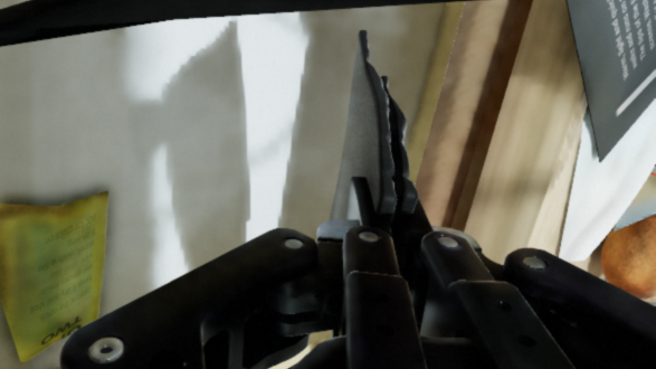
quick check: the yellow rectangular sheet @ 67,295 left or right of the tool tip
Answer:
Left.
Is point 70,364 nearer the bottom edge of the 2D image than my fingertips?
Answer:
Yes.
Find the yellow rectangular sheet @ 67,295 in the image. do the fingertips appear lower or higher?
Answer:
Higher.
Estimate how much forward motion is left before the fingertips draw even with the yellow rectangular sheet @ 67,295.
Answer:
11.1 cm.
